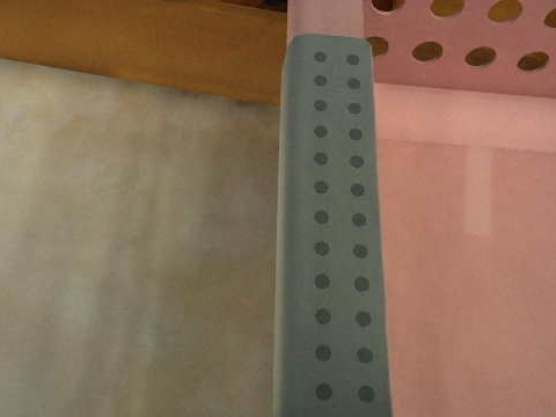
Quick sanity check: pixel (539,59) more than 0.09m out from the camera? yep
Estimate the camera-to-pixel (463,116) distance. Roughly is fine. ~0.18m
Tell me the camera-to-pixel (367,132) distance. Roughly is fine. ~0.08m
